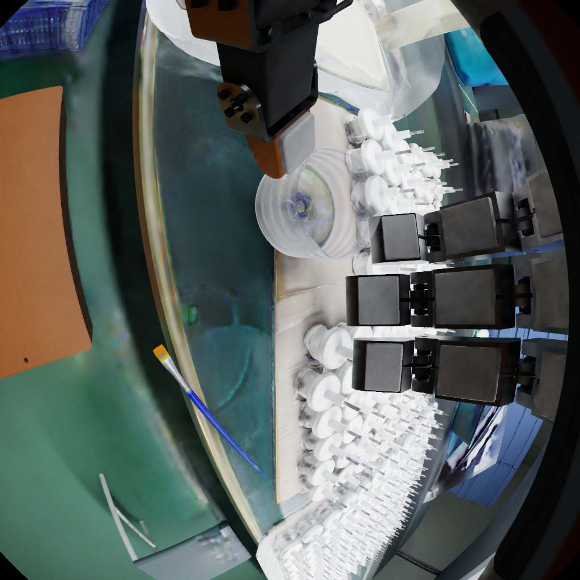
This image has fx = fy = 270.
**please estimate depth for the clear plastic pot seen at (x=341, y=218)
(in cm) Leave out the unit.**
17.5

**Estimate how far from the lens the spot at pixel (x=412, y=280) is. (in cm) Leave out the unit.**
14.3

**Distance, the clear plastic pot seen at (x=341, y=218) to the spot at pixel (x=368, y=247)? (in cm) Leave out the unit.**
10.7

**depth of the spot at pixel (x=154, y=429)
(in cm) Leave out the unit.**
83.4

